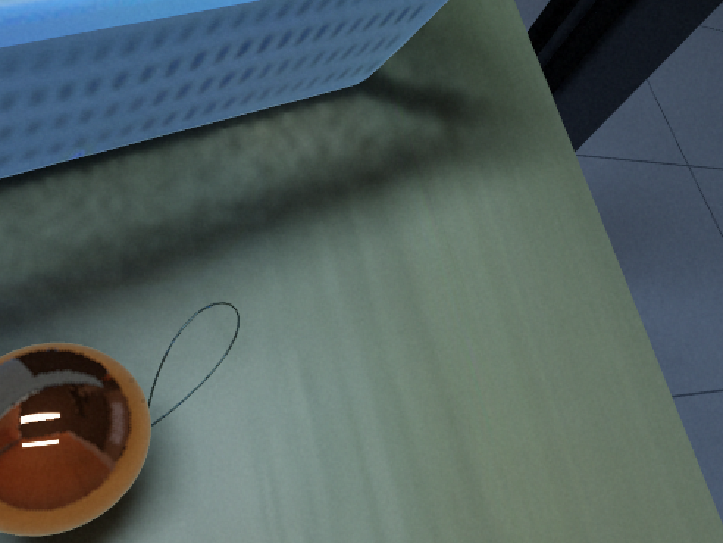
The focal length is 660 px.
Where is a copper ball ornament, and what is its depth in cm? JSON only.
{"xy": [13, 455], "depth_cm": 14.2}
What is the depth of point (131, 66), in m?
0.19
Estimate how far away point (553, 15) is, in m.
0.74
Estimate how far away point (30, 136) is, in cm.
19.4
